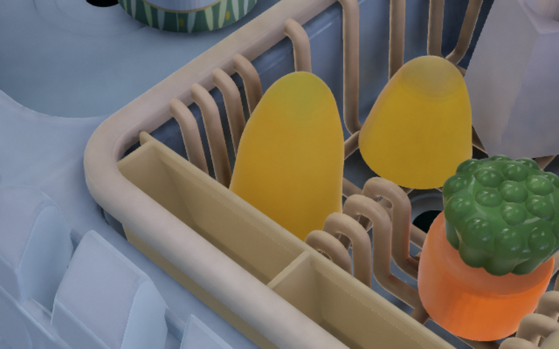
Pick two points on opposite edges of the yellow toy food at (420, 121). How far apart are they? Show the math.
Real size ≈ 3.7 cm
Edge pixels: (377, 99), (472, 149)
Size in pixels = sqrt((472 - 377)^2 + (149 - 99)^2) = 107 px
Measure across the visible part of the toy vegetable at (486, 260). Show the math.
Real size ≈ 5.0 cm
Edge pixels: (461, 336), (521, 158)
Size in pixels = sqrt((521 - 461)^2 + (336 - 158)^2) = 188 px
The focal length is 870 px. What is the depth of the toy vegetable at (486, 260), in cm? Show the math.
Distance = focal length * real size / size in pixels = 870 * 5.0 / 188 = 23.1 cm
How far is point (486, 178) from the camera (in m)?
0.214
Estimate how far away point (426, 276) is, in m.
0.231
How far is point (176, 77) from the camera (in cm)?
24.1
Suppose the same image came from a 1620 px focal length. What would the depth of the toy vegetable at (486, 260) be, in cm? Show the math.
Distance = focal length * real size / size in pixels = 1620 * 5.0 / 188 = 43.1 cm
